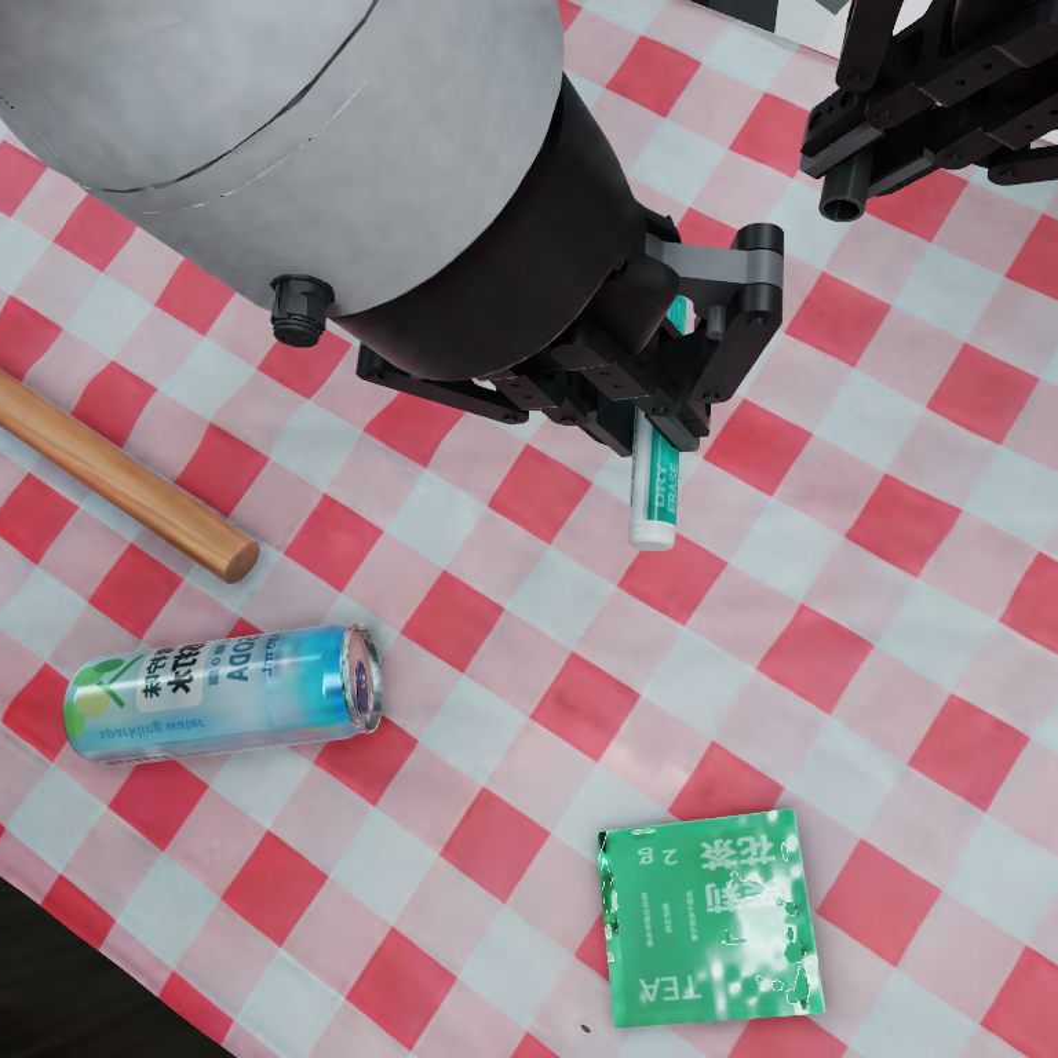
<question>For the green flat packet near (714, 920), is its width over 20 centimeters? (yes/no)</question>
<answer>no</answer>
<question>Report the depth value at the green flat packet near (714, 920). Measure in cm.</question>
<answer>45.4 centimeters</answer>
<question>Compute the depth of the brown wooden rod near (215, 546) in camera coordinates. Measure in cm.</question>
<answer>51.9 centimeters</answer>
